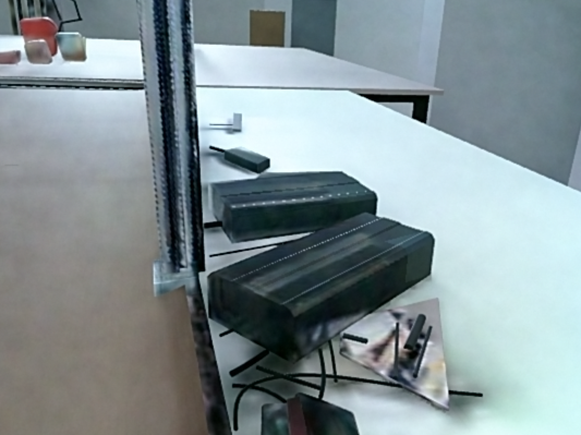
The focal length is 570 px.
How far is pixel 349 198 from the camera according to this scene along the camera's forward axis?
32.69 inches

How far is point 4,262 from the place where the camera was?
69.2 cm

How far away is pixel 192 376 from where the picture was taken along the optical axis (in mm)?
465

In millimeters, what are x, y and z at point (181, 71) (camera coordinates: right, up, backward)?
(-103, 139, -558)

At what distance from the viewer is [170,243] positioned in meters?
0.618

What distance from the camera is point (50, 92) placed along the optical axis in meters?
1.941

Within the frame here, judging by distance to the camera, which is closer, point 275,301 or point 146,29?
point 275,301

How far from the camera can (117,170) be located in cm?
108.5

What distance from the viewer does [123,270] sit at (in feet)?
2.222

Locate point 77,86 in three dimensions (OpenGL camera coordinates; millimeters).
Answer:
(-768, 471, -2137)

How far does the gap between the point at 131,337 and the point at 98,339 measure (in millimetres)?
30

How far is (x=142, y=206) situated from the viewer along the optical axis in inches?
35.01

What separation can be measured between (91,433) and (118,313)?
0.179 meters

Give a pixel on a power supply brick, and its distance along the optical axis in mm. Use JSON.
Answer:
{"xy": [268, 302], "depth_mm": 504}

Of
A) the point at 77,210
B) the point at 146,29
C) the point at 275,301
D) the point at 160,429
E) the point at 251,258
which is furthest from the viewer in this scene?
the point at 77,210

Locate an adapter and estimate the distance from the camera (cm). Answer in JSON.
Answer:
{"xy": [255, 164], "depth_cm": 108.8}

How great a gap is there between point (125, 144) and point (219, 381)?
2.990 feet

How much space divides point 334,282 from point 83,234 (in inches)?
15.94

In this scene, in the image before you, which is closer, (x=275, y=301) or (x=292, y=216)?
(x=275, y=301)
